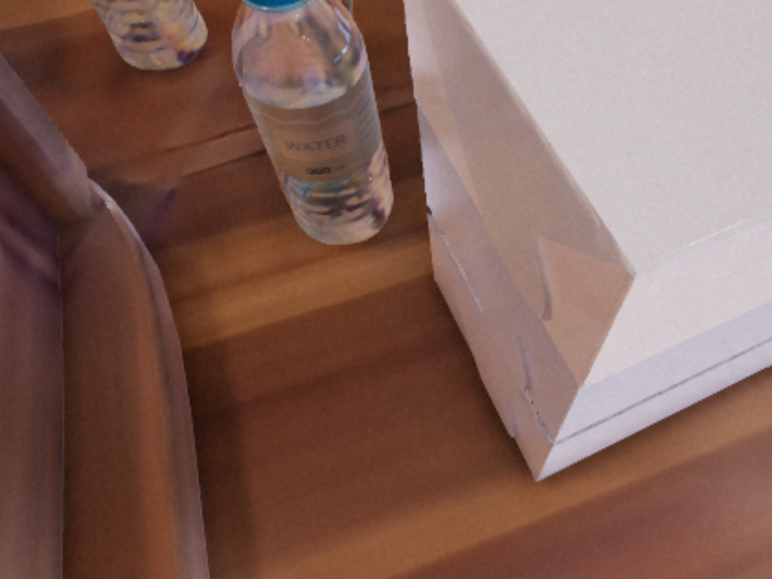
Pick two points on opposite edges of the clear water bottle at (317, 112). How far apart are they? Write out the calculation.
True span: about 5.3 cm
Edge pixels: (257, 125), (374, 101)
Span in the image = sqrt((374 - 257)^2 + (125 - 101)^2) = 119 px
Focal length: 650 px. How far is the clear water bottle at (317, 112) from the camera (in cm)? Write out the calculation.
Depth = focal length * true span / span in the image = 650 * 5.3 / 119 = 28.9 cm
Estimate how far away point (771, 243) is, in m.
0.14
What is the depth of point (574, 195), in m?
0.13
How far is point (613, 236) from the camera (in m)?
0.13
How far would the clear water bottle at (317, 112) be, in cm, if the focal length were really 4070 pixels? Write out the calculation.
Depth = focal length * true span / span in the image = 4070 * 5.3 / 119 = 181.3 cm
